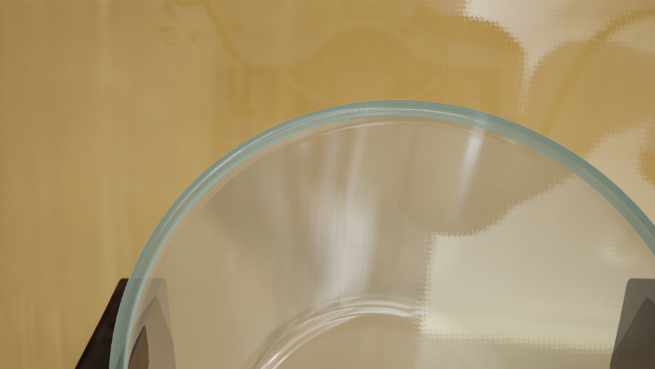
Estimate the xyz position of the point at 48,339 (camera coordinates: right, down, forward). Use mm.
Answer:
(-99, 55, 241)

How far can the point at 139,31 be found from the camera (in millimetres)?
207

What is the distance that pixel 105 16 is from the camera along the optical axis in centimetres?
20.6

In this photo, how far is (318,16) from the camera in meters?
0.204

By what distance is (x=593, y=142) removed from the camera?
214mm

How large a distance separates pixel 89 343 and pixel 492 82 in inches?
5.92

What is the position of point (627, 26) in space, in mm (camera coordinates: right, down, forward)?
(90, -47, 203)

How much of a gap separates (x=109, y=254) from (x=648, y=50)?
7.26 inches

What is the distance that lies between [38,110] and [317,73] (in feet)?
0.294

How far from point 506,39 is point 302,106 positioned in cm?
6.5

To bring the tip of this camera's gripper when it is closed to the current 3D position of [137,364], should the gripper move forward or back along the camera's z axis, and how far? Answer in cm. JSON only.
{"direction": "back", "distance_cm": 3.1}

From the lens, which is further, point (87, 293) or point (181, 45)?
point (87, 293)

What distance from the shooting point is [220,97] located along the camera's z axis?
0.213m

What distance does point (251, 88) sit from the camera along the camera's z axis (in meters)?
0.211

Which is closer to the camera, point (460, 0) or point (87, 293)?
point (460, 0)

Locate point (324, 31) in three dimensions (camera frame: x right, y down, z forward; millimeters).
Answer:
(-1, -46, 206)

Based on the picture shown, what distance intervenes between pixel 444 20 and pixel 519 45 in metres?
0.024

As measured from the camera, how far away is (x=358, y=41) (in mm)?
206

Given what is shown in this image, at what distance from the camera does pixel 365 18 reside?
0.670 ft

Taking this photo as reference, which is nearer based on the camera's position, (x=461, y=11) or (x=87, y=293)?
(x=461, y=11)

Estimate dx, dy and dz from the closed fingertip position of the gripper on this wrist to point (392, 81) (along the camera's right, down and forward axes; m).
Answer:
(0.008, -0.052, 0.081)

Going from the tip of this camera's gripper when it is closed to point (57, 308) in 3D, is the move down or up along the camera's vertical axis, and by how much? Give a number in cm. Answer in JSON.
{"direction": "down", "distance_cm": 2.3}

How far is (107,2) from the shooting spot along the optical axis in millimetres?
204

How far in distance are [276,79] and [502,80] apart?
0.070 meters

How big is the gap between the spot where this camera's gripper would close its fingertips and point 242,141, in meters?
0.102
